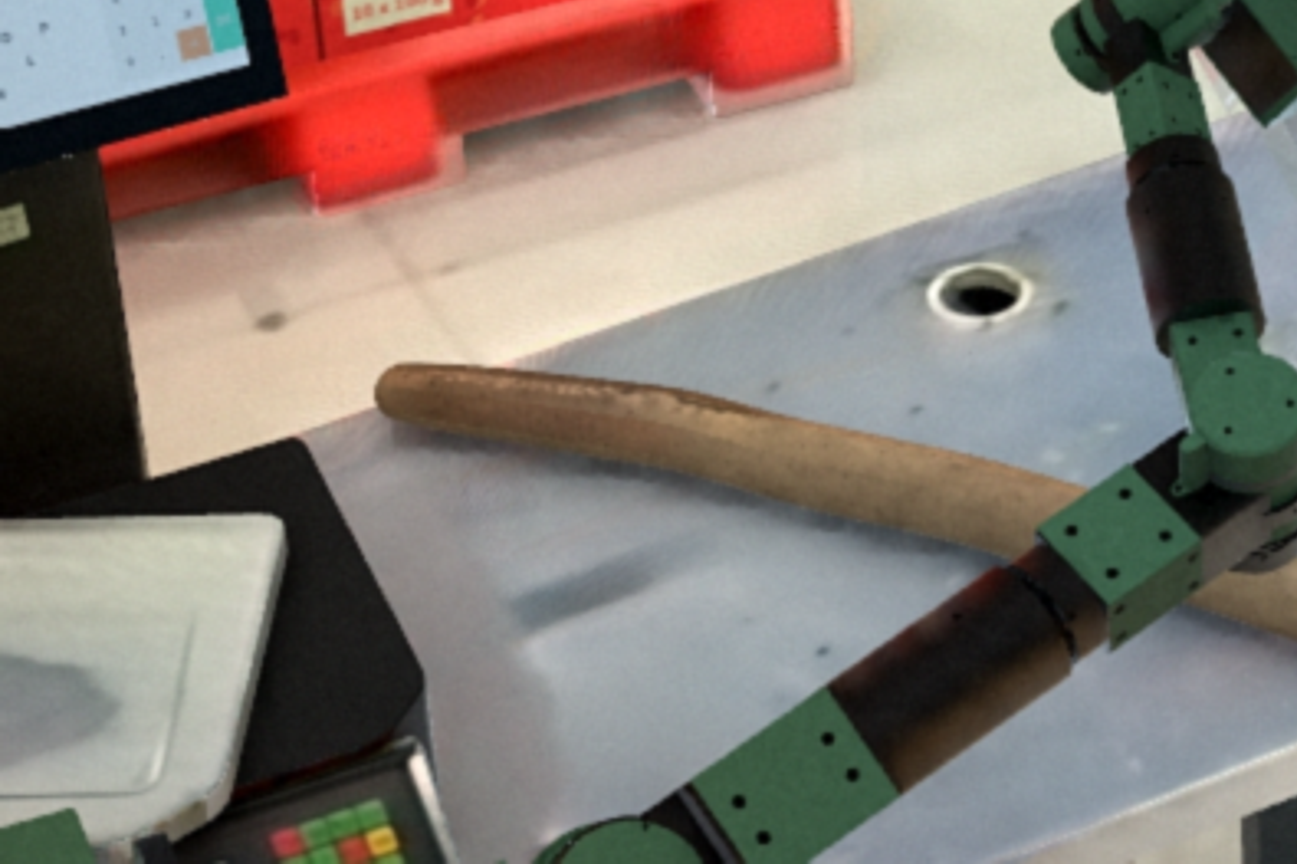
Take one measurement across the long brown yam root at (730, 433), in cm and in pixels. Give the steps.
Real span ~ 5.1 cm
Edge pixels: (720, 482), (738, 402)
Span in the image = sqrt((738 - 720)**2 + (482 - 402)**2) = 82 px
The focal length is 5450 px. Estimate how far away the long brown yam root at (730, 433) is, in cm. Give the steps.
Distance = focal length * real span / span in the image = 5450 * 5.1 / 82 = 339.0 cm
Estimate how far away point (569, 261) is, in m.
5.054
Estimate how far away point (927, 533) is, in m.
3.402
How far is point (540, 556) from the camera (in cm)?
341.9
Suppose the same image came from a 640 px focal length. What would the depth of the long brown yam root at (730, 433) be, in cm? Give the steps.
Distance = focal length * real span / span in the image = 640 * 5.1 / 82 = 39.8 cm
